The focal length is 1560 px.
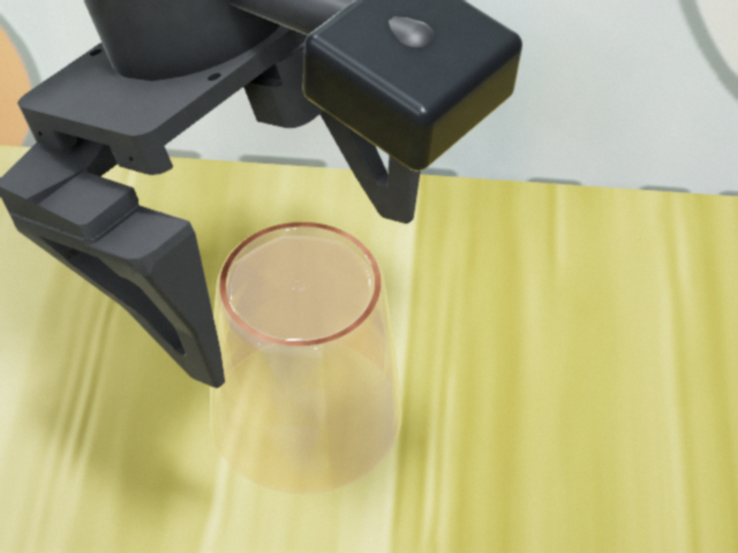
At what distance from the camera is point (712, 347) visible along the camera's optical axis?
0.605 metres

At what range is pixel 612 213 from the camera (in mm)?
650

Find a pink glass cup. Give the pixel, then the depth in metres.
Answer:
(315, 426), 0.534 metres

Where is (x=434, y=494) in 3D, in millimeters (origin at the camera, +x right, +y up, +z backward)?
(23, -79, -562)

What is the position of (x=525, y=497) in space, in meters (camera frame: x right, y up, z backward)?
(0.056, -0.079, -0.561)

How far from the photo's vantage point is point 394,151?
0.394 m

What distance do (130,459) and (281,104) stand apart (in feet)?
0.583

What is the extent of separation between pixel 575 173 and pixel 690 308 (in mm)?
94

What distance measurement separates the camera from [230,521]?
554mm

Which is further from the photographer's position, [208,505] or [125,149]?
[208,505]

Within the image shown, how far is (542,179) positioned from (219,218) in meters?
0.145

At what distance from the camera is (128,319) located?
24.10 inches

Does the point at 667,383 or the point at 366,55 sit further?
the point at 667,383

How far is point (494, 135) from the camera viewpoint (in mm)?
668

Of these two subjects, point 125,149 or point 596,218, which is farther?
point 596,218

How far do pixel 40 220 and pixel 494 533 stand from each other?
202mm

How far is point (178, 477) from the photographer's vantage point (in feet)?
1.856

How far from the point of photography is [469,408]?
586 mm
